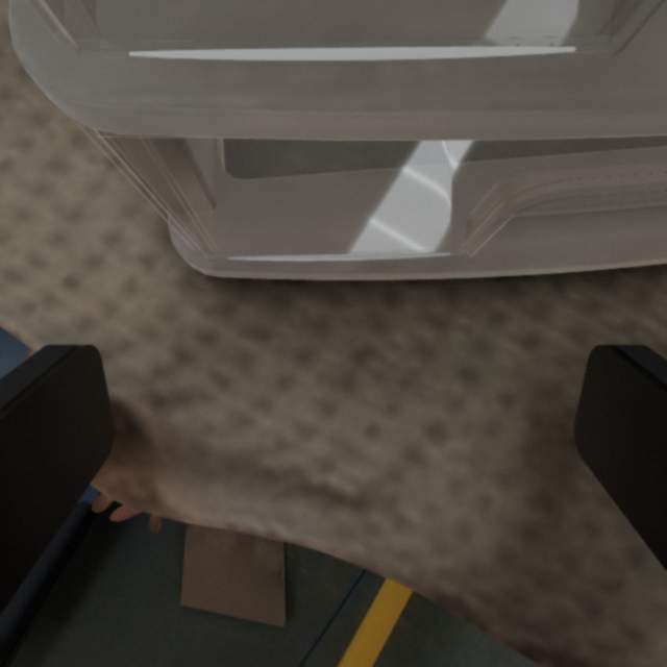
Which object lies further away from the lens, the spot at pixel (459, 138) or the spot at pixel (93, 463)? spot at pixel (93, 463)
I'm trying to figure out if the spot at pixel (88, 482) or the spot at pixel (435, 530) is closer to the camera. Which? spot at pixel (88, 482)
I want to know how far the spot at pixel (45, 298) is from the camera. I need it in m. 0.125
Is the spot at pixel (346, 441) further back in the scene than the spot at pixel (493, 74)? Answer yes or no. Yes
